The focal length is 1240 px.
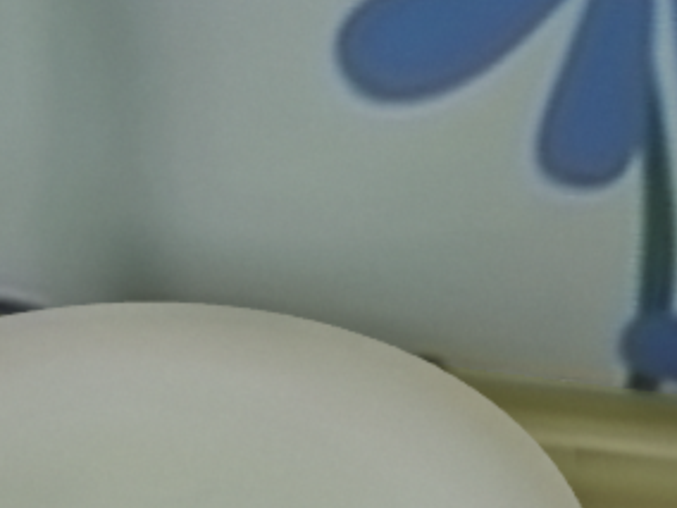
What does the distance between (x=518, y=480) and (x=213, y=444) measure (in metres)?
0.08

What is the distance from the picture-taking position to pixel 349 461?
0.31 metres

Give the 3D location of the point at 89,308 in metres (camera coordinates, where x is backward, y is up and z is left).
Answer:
(-0.358, -0.016, 0.071)

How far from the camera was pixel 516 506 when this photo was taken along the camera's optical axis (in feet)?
0.94

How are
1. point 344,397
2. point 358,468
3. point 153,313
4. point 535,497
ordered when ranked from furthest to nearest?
point 153,313
point 344,397
point 358,468
point 535,497

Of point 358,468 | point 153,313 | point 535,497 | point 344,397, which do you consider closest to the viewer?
point 535,497

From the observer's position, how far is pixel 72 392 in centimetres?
33.5

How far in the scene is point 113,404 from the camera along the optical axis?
33.4 cm

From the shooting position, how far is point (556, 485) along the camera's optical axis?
29.0cm

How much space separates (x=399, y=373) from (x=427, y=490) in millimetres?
43

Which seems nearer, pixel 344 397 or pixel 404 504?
pixel 404 504

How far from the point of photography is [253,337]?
351 mm

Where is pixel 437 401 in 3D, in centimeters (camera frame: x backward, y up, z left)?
(-32.4, -3.9, -2.6)

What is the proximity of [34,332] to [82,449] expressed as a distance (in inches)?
1.88

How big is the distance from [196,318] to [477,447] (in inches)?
3.74

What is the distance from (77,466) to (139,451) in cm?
1.6

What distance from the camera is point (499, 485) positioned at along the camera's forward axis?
0.29 meters

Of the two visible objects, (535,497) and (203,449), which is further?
(203,449)

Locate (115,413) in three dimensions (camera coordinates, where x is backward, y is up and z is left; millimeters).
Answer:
(-330, -42, 59)

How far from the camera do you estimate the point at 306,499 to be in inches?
11.79

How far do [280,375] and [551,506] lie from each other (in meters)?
0.09

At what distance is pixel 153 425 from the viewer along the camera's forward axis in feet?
1.07
